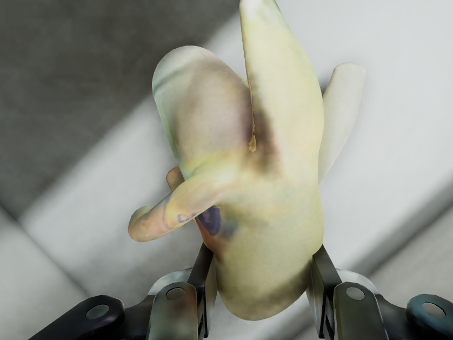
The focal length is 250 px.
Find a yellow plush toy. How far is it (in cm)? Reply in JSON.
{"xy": [278, 132], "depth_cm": 8.0}
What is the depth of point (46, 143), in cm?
15.5
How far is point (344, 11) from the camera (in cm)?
15.0
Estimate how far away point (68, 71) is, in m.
0.152
